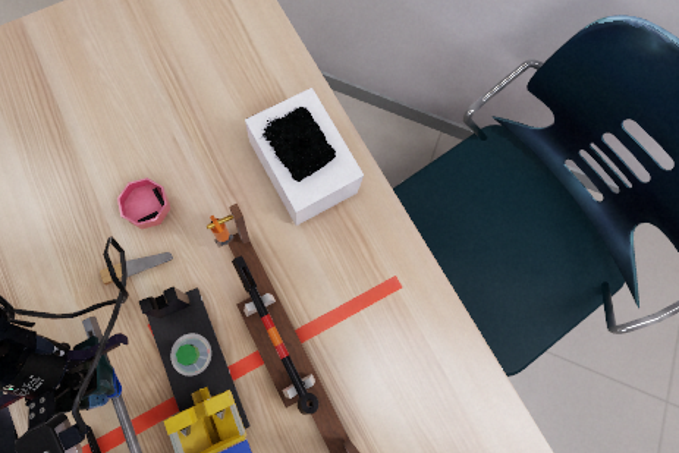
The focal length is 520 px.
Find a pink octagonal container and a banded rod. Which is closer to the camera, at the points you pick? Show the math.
Pink octagonal container: pixel (132, 201), depth ~ 75.7 cm
Banded rod: pixel (254, 295), depth ~ 66.3 cm
Depths: 66.3 < 75.7
Answer: banded rod
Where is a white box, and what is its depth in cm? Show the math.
Pixel: (313, 200)
Edges: (276, 104), (332, 205)
Span in pixels = sqrt((332 - 276)**2 + (205 - 104)**2) = 115 px
Real span ~ 16.6 cm
Distance = focal length * real span / span in pixels = 520 * 16.6 / 115 = 75.1 cm
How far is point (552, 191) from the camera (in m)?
1.171
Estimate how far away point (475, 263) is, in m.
1.112
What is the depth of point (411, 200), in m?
1.151
